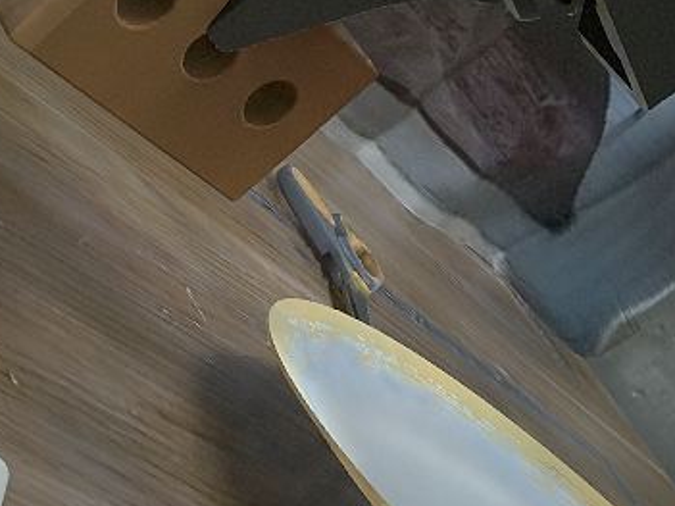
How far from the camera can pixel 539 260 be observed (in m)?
1.431

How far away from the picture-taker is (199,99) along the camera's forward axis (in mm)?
445

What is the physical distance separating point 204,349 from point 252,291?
0.118 m

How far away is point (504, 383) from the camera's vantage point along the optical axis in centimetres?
109.9

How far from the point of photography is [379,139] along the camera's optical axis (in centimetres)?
125.1

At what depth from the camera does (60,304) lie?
0.531 m

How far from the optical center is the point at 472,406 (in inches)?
27.80

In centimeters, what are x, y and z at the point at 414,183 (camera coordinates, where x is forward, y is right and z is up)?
(127.3, 5.6, 5.0)

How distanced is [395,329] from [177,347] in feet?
1.133

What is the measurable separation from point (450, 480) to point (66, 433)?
20.6 centimetres

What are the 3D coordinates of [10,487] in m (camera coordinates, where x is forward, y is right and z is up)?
(0.413, -0.078, -0.056)

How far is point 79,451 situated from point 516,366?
74.9 cm

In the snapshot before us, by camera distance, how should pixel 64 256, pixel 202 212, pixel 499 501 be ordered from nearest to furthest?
pixel 64 256
pixel 499 501
pixel 202 212

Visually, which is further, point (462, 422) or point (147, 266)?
point (462, 422)

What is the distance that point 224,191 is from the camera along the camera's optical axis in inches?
18.68

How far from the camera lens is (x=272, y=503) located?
0.565m

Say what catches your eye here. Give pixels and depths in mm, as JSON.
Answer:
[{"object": "plate", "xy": [433, 480], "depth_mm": 614}, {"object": "scissors", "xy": [366, 276], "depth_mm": 903}]

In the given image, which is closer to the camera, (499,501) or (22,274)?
(22,274)
